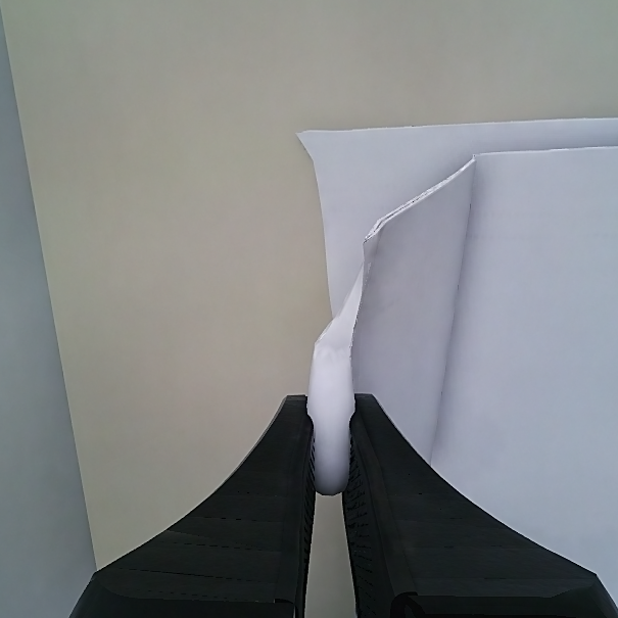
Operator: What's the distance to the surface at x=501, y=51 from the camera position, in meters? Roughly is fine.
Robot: 0.15 m
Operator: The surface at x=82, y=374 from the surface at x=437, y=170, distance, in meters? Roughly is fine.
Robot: 0.19 m
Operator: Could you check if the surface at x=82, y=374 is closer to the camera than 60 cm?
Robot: yes
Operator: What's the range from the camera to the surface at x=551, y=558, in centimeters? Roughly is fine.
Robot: 6 cm
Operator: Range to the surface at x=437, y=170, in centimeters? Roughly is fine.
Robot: 17 cm
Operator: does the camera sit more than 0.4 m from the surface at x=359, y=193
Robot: no
